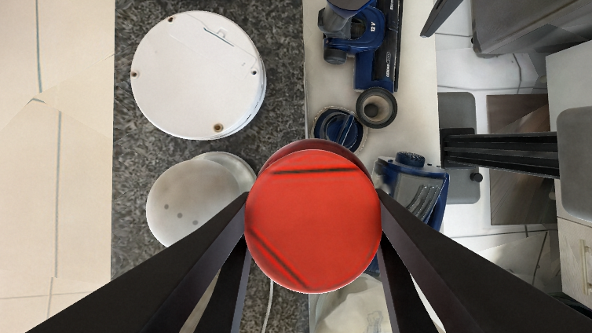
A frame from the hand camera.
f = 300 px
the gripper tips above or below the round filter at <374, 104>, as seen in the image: Below.
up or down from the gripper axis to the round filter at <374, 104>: Down.
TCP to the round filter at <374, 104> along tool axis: 41.4 cm.
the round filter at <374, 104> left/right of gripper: Right.
